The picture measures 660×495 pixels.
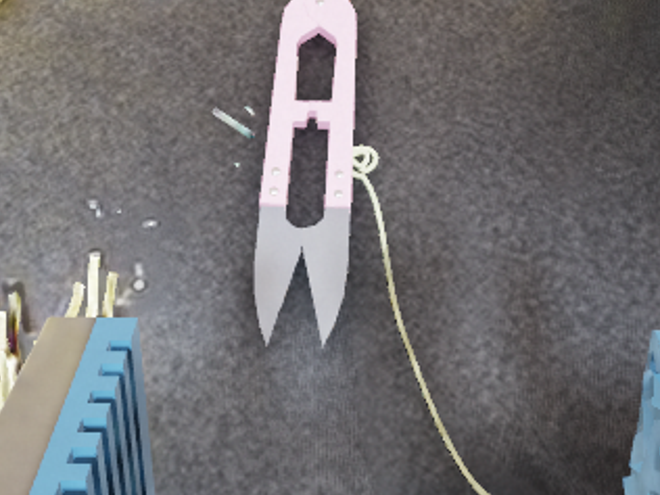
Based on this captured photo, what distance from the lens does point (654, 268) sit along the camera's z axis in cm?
28.0

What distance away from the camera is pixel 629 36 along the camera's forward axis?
311 millimetres

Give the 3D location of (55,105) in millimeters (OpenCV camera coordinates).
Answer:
(-78, -40, 301)

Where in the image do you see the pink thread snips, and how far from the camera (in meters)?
(320,9), 0.309 meters

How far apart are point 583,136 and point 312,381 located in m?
0.103

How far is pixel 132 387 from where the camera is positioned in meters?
0.105

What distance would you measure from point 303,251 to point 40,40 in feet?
0.342

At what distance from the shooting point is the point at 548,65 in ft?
1.005

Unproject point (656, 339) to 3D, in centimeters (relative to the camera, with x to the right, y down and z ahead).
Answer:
(3.2, 0.9, 10.4)

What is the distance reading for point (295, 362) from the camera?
0.883ft

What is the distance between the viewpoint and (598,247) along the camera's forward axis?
282mm

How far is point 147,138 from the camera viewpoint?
11.66 inches

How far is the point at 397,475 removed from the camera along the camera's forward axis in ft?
0.844

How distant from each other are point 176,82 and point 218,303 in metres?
0.070
